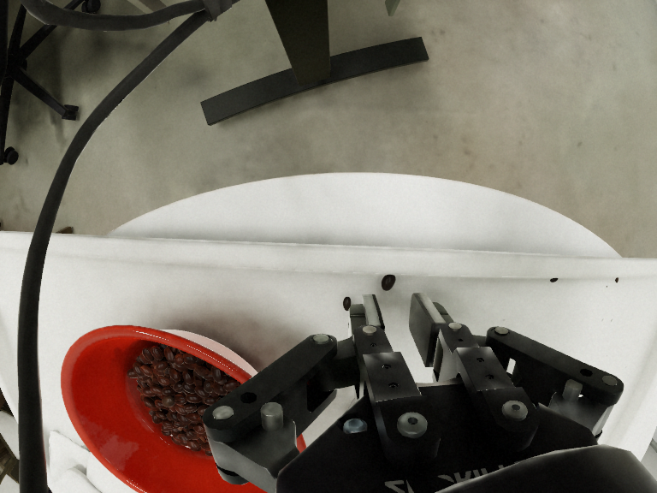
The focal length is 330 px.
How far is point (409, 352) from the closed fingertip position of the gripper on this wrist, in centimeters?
4.5

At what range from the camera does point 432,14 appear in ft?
2.510

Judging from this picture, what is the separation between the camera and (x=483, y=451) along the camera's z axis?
0.061 metres

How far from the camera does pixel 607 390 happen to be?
0.226 ft

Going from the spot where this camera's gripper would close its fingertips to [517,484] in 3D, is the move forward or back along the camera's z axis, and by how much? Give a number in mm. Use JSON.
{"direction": "back", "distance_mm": 137}

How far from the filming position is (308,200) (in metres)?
0.179

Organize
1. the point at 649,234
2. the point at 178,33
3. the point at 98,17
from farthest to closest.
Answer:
the point at 649,234
the point at 178,33
the point at 98,17

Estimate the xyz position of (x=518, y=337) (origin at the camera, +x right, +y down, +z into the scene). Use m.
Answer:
(0.073, 0.035, 0.109)

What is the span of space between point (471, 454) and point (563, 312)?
183 mm

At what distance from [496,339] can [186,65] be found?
3.346 ft

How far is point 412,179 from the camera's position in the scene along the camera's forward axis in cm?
17.5

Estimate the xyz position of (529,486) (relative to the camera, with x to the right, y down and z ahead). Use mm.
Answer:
(25, 29, 28)

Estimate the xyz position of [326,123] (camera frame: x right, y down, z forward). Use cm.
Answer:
(-0.6, -33.2, 85.1)

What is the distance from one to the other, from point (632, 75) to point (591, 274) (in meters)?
1.357

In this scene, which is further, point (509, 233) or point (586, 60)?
point (586, 60)

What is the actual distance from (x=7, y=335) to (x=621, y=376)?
1.903 feet

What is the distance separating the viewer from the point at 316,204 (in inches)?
7.05

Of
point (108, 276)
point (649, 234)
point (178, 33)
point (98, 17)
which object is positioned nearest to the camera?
point (98, 17)

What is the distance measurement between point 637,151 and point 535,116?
54.1 cm

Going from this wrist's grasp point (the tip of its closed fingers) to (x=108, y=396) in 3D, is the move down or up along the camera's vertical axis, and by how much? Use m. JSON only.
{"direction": "down", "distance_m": 0.071}

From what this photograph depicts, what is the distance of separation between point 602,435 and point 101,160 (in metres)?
1.306

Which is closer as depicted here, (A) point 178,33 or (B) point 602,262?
(A) point 178,33

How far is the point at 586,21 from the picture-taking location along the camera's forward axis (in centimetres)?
72.8

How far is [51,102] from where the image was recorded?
0.720 m

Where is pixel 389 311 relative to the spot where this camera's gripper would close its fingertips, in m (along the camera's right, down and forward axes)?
(0.003, 0.004, 0.021)

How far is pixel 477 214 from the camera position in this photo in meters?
0.179

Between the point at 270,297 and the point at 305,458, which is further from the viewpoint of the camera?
the point at 270,297
